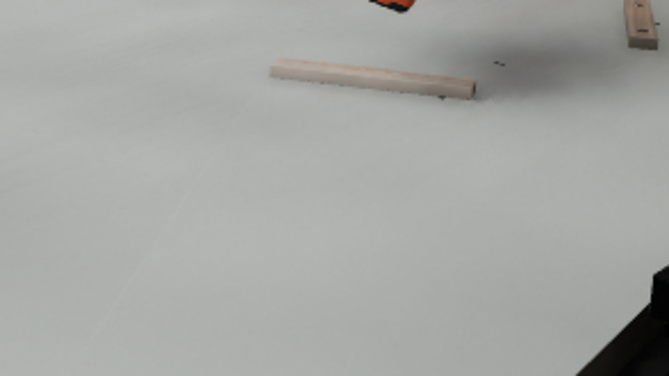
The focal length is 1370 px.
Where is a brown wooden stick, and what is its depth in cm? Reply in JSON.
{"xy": [640, 23], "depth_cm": 87.3}
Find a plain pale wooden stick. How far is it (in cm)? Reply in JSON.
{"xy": [349, 78], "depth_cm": 72.1}
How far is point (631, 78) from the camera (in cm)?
77.3
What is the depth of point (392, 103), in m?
0.698
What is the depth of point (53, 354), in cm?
42.3
